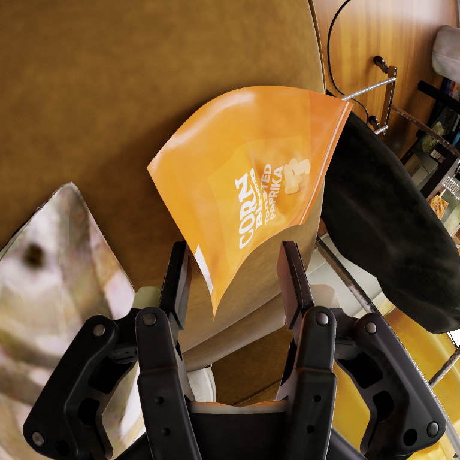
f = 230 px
In the left-right direction, how far is point (x=259, y=159) from the fingers, in inches?
=> 0.6 inches to the right
Which way is point (x=286, y=44), left or right of the gripper jaws?
=> right
Relative to my fingertips, how far to the side is the orange packet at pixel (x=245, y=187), in inches?
=> 0.2 inches to the right
How far is it from the fingertips to point (x=251, y=109), in inches?
=> 2.8 inches
From the tips of the fingers, how far forward along the approach axis is the orange packet, in inches?
=> 0.8 inches
How deep is point (x=259, y=159) relative to the fingertips, in the gripper's pointing direction, in inches?
=> 1.5 inches
how much further forward from fingertips to point (x=286, y=44)
Give it in inches.
=> 2.4 inches
